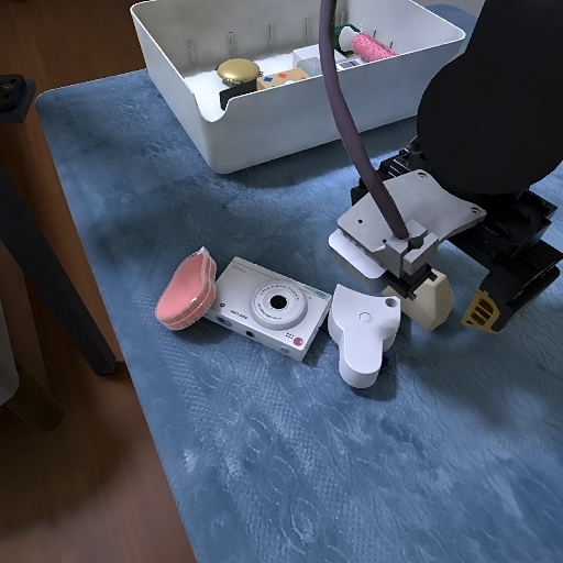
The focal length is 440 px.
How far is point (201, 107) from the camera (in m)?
0.55
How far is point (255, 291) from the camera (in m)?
0.35
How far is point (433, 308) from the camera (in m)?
0.34
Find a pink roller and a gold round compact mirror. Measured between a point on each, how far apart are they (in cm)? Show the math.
Pink roller: pixel (362, 41), depth ≈ 54.7 cm
Gold round compact mirror: pixel (228, 67), depth ≈ 57.9 cm
Gap in the image plane ≈ 17.1 cm
Depth gap = 57.9 - 54.7 = 3.2 cm
Straight-line distance = √(gap in the image plane² + depth gap²) = √(17.1² + 3.2²) = 17.4 cm
